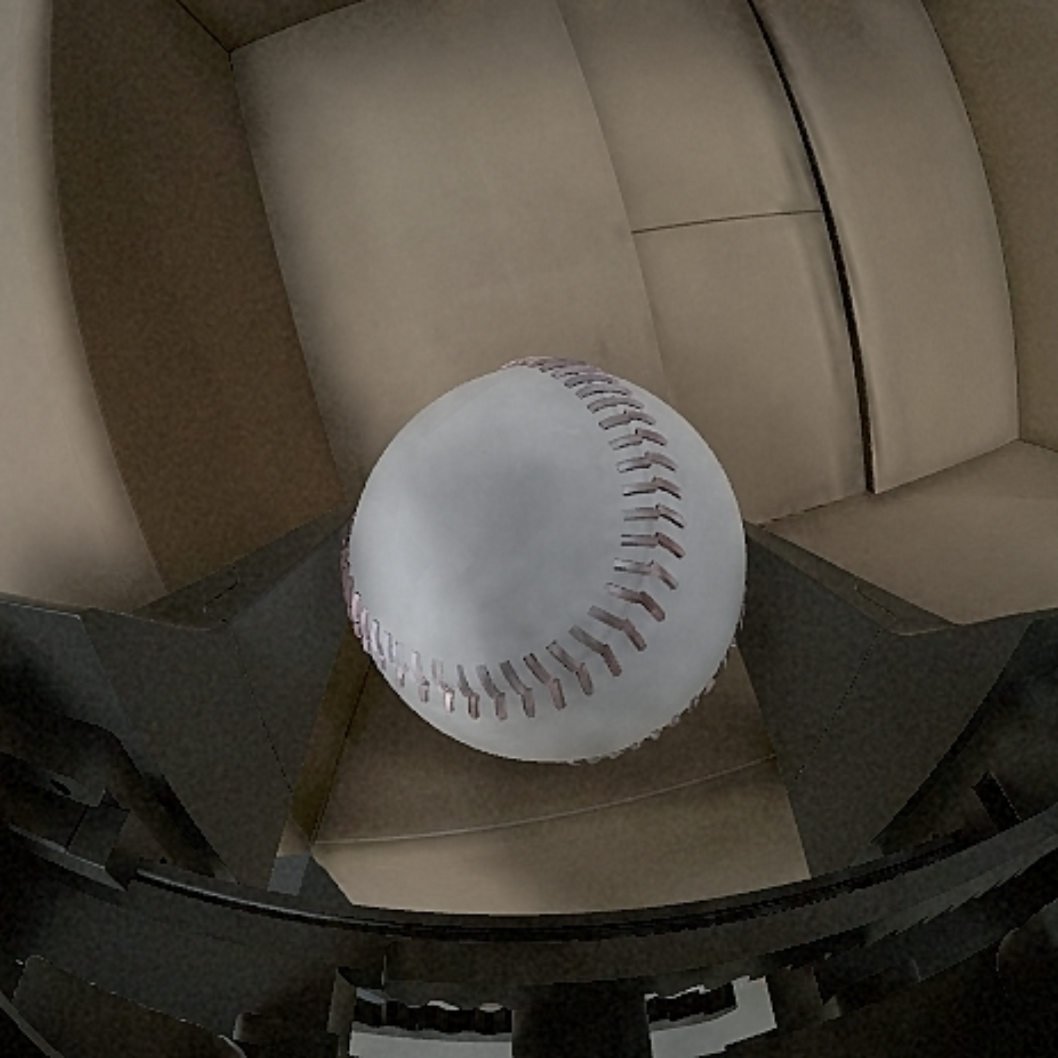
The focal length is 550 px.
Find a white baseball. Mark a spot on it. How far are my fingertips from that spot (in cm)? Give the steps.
Where the fingertips would meet: pixel (534, 535), depth ≈ 11.2 cm
White baseball: pixel (544, 497), depth ≈ 6.8 cm
Forward = object depth - fingertip depth = 6.8 - 11.2 = -4.4 cm
Right of the fingertips ≈ -0.2 cm
Down from the fingertips ≈ -0.7 cm
Total distance = sqrt(forward^2 + right^2 + down^2) = sqrt((-4.4)^2 + (-0.2)^2 + (-0.7)^2) = 4.5 cm
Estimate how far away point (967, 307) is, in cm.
14.6
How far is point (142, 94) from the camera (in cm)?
7.5
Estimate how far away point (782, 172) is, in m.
0.138
